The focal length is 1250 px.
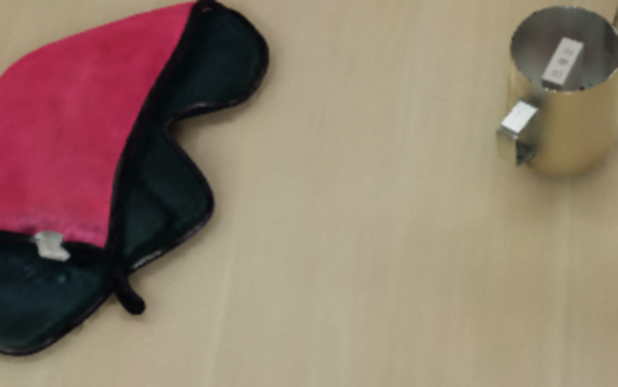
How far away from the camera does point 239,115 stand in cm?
78.1

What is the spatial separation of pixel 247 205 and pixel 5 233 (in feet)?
0.45

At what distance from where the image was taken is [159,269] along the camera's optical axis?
0.73 m

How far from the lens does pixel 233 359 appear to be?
0.69 metres

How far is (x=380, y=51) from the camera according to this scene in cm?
79.5

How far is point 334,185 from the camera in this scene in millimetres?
746

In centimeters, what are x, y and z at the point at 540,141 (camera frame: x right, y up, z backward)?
(13.3, 3.0, -70.5)

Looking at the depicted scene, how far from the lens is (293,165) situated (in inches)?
29.78

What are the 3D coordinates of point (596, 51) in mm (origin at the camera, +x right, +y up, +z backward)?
(169, 83, -718)

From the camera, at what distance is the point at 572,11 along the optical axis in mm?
697

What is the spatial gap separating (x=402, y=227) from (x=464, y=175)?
51mm

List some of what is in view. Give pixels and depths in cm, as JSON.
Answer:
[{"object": "silver metal pitcher", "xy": [548, 125], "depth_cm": 69.0}]

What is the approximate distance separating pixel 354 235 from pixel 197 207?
0.09 m

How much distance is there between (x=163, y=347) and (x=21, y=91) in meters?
0.19

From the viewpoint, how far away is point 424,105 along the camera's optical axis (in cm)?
76.9
